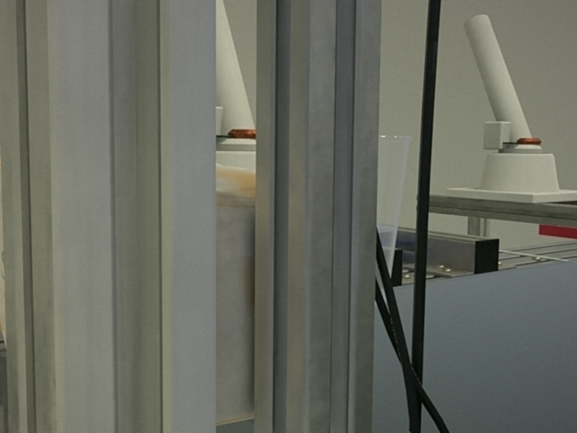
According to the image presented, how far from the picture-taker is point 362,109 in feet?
0.72

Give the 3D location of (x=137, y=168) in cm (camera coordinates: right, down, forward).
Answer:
(-3.6, -1.1, 16.2)

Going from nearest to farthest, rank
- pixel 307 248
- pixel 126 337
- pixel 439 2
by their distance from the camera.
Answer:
pixel 126 337
pixel 307 248
pixel 439 2

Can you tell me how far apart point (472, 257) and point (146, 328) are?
18.49 inches

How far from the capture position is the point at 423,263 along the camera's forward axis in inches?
9.61

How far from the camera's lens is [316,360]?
0.709 ft

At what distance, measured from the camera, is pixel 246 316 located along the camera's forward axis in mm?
244

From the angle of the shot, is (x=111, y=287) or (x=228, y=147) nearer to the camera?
(x=111, y=287)

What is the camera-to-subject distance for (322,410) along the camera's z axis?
8.64 inches

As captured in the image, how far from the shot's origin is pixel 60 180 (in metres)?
0.14

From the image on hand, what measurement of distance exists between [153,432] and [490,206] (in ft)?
3.25

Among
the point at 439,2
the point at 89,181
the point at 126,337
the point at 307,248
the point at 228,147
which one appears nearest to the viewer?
the point at 89,181

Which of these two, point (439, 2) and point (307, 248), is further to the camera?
point (439, 2)

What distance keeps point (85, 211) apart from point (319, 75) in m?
0.09

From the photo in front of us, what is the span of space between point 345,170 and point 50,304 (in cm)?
11.2

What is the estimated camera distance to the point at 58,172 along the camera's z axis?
140 mm

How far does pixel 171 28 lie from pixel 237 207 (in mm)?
101

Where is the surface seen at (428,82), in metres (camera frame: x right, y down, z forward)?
(0.049, -0.047, 0.239)

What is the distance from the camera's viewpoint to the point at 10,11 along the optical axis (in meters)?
0.16

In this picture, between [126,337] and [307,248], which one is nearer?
[126,337]

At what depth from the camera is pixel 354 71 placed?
21.7 cm

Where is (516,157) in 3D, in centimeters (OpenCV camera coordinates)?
(36.0, -9.3, 108.2)
